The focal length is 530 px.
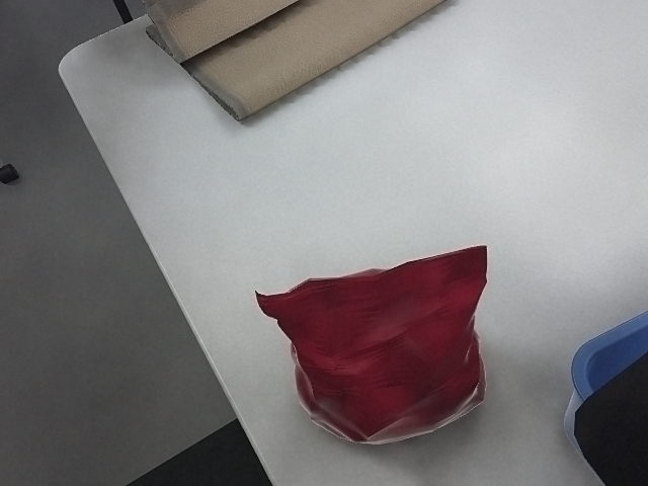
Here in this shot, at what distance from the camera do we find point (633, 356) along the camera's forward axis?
0.256 m

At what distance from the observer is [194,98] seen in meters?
0.504

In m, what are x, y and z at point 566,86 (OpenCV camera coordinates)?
(0.198, -0.128, 0.435)

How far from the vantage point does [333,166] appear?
0.422m

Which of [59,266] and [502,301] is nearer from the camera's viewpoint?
[502,301]

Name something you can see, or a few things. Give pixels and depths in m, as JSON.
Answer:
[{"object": "red bag", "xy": [402, 318], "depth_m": 0.248}]

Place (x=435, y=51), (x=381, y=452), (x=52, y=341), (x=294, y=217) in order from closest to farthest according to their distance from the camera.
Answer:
(x=381, y=452)
(x=294, y=217)
(x=435, y=51)
(x=52, y=341)

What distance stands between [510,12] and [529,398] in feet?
1.237

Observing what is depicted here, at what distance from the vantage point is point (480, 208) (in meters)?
0.376

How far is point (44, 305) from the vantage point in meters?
1.396

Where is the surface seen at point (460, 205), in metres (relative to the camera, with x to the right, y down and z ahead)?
(0.097, -0.027, 0.380)

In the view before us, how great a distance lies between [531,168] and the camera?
0.390 meters

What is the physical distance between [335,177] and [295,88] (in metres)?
0.114

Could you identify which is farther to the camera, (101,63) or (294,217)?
(101,63)

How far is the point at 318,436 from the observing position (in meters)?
0.300

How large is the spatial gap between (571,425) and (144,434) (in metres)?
1.067

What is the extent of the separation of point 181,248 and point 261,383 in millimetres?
129

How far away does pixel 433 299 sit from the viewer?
0.247 m
